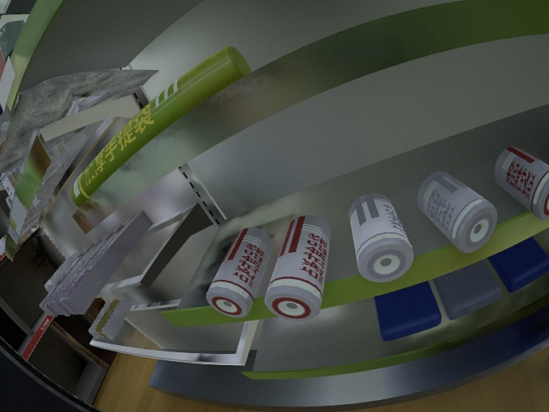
Is it point (x=250, y=301) or the white bag roll seen at (x=289, y=279) that's closer to the camera? Tell me briefly.
Answer: The white bag roll seen at (x=289, y=279) is closer.
Is it point (x=98, y=328) or point (x=502, y=281) that's closer to the camera? Tell me briefly.
Answer: Point (x=502, y=281) is closer.
Is it the cling wrap box seen at (x=88, y=282) or point (x=280, y=270) that's closer to the camera? Tell me briefly.
Answer: Point (x=280, y=270) is closer.
